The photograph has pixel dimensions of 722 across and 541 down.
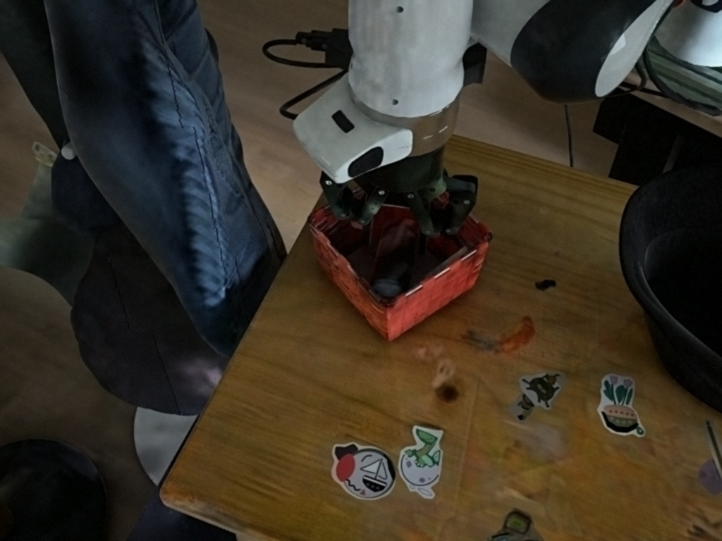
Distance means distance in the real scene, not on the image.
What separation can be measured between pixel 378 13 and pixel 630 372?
0.442m

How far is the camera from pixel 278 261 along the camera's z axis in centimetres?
100.3

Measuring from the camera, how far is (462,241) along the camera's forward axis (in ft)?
2.990

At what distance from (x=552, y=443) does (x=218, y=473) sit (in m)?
0.298

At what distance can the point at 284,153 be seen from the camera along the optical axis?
2292 mm

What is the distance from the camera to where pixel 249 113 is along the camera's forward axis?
7.778ft

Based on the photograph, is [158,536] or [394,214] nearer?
[394,214]

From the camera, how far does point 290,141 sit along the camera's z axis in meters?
2.316

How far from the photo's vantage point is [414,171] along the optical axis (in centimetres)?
75.5

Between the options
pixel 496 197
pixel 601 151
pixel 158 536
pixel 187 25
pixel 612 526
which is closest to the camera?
pixel 612 526

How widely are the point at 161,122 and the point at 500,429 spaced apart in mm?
407

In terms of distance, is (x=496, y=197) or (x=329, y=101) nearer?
(x=329, y=101)

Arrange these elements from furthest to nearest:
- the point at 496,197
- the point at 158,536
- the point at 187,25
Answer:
the point at 158,536, the point at 496,197, the point at 187,25

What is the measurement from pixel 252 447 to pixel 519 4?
1.452 ft

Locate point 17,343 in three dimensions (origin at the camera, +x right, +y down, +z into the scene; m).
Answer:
(-0.732, 0.156, 1.982)

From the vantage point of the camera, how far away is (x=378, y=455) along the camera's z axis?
82.6cm

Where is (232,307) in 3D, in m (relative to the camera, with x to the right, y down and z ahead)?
(-0.131, 0.038, 0.944)

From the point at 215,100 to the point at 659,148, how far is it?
34.94 inches

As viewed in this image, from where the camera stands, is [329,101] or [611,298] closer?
[329,101]

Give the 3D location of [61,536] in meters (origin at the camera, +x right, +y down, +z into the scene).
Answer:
(-0.547, 0.486, 1.698)

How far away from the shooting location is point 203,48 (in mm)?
961

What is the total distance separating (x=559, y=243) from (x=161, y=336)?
0.527 meters

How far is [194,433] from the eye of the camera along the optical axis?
2.751 feet
